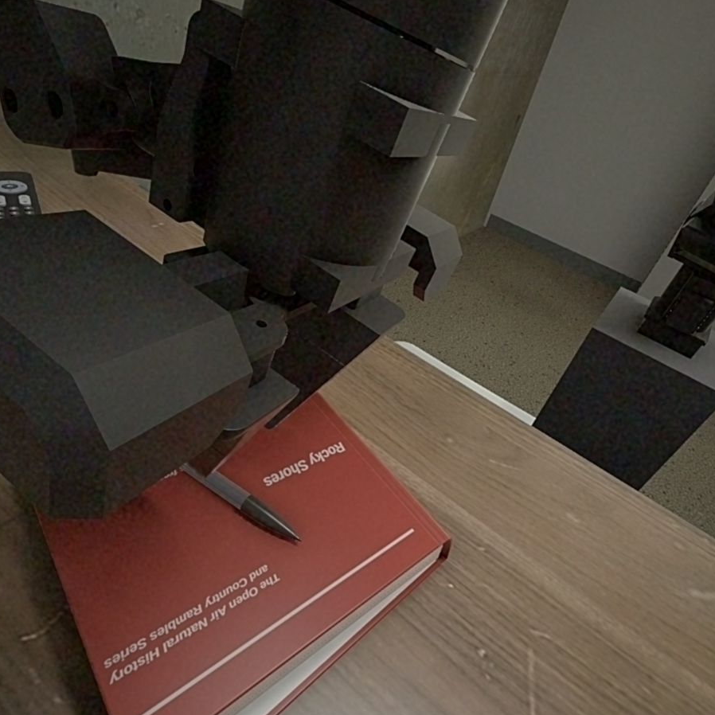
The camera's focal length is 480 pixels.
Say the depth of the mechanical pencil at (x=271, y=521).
0.214 m

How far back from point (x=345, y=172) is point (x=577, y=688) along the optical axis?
0.112 m

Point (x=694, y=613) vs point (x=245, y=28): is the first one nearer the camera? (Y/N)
N

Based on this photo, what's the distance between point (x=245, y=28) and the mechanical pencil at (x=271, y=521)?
0.181 m

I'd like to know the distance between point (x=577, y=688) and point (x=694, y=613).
0.098 m

